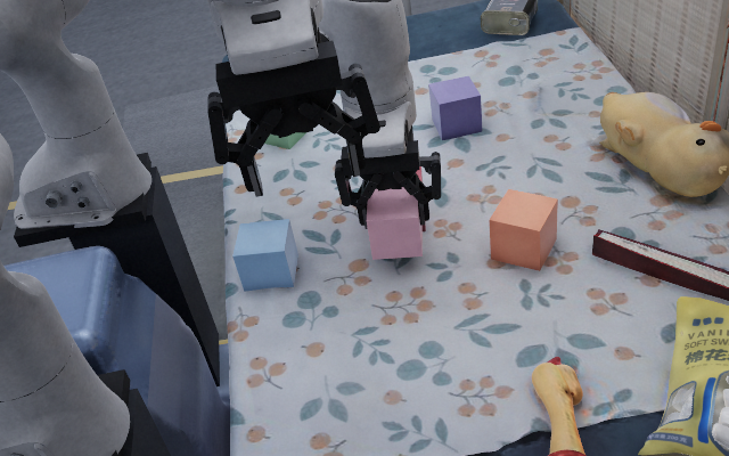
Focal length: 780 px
- camera to the purple cube near (455, 102) distance pls
Answer in inches.
- 49.9 inches or so.
- So how far away from us is pixel (477, 48) in this picture (inches)?
- Estimated at 60.4 inches.
- Who's closer to the camera, the yellow rubber chicken near (555, 383) or the yellow plush toy near (678, 161)?
- That would be the yellow rubber chicken.
- Looking at this photo, what's the depth of the orange cube near (533, 225) (inches)?
- The orange cube near (533, 225) sits about 39.8 inches away.
- Give me the range from the camera to the blue cube near (273, 254). Answer in inches.
- Around 41.1 inches.
- i need the depth for the dark red slab near (710, 279)
Answer in inches.
- That's 38.0 inches.
